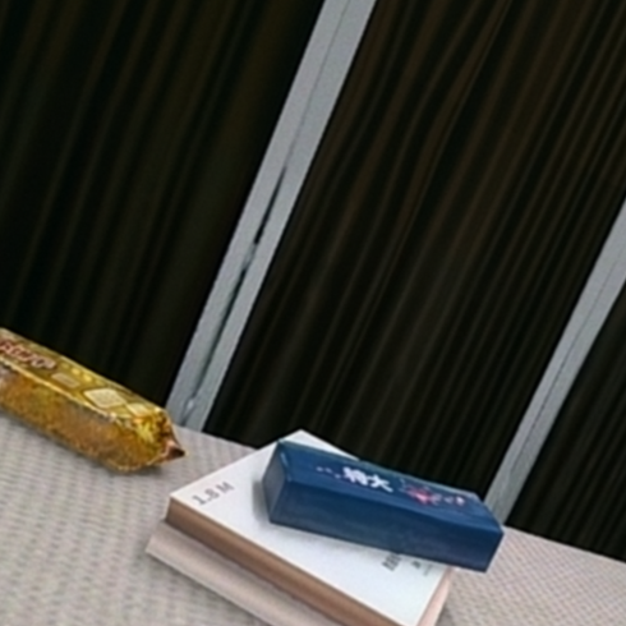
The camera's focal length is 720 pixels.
In the real world, how long is the dark blue long box at (372, 492)?
(A) 17 centimetres
(B) 4 centimetres
(C) 9 centimetres
(A)
Is the flat rectangular block at (304, 571) nearer to the camera than the golden snack package, or the other way round?
(A) the golden snack package
(B) the flat rectangular block
(B)
distance the golden snack package at (146, 435) and the dark blue long box at (372, 492)
(A) 47 centimetres
(B) 29 centimetres
(C) 18 centimetres
(C)
